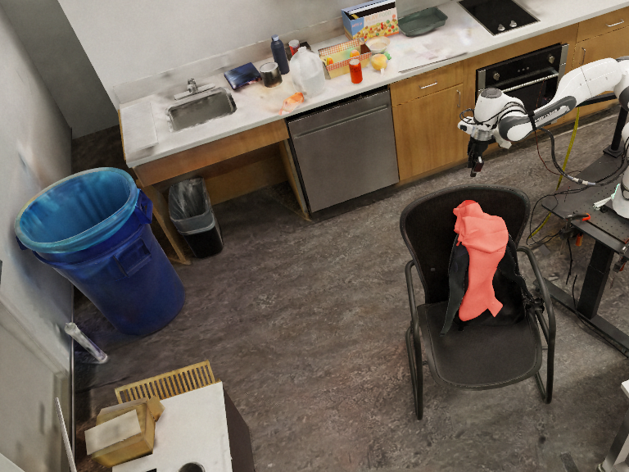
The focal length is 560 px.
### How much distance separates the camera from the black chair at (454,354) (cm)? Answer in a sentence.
The camera is separated from the black chair at (454,354) by 235 centimeters.

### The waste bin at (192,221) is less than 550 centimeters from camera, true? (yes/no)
yes

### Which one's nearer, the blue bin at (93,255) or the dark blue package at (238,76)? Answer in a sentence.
For the blue bin at (93,255) versus the dark blue package at (238,76), closer to the camera is the blue bin.

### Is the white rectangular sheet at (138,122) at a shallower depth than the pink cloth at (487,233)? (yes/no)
no

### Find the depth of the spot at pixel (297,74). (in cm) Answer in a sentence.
The z-distance from the camera to the spot at pixel (297,74) is 300 centimeters.

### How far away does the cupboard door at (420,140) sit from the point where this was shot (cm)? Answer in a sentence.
Relative to the camera, the cupboard door at (420,140) sits at a depth of 345 centimeters.

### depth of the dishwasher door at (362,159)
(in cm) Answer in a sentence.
From where the picture was taken, the dishwasher door at (362,159) is about 340 centimeters away.

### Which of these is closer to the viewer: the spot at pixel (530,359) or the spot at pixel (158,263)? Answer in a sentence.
Between the spot at pixel (158,263) and the spot at pixel (530,359), the nearer to the camera turns out to be the spot at pixel (530,359).

